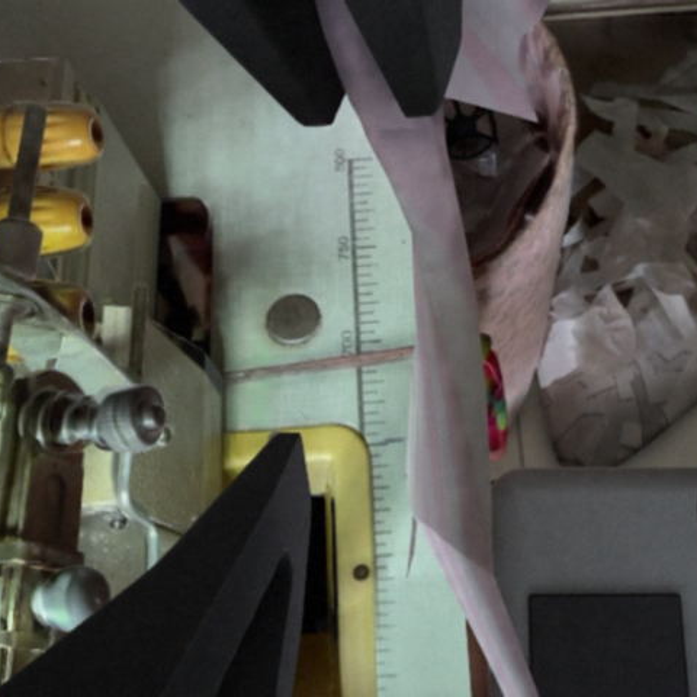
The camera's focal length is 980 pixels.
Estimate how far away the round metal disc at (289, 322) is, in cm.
45.2
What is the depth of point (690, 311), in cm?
116.8
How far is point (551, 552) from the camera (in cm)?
97.5
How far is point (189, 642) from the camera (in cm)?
8.1
